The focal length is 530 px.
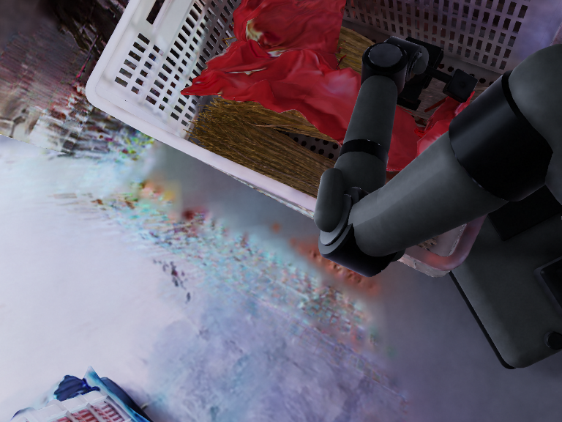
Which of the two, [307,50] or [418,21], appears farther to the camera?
[418,21]

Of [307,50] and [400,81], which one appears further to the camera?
[307,50]

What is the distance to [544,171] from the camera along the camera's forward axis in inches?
15.26

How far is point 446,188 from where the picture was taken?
17.13 inches

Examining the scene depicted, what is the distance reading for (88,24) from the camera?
1642 mm

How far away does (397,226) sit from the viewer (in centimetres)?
49.7

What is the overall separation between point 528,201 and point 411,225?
3.059 feet

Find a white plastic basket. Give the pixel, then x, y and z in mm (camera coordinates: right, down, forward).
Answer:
(168, 16), at (-193, -333, 902)

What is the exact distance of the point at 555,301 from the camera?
46.92 inches

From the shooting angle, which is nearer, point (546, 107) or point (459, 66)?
point (546, 107)

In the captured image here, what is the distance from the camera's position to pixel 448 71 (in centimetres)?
100.8

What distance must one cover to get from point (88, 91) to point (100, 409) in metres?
1.057

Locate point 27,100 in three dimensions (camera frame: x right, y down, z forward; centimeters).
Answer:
(-76.3, -33.3, 158.2)

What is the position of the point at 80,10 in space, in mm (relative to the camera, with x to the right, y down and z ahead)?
(-605, -603, 1584)

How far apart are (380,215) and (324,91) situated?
452 millimetres

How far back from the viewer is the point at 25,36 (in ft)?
4.818

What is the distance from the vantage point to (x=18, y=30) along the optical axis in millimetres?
1438

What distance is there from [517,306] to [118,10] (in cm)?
148.4
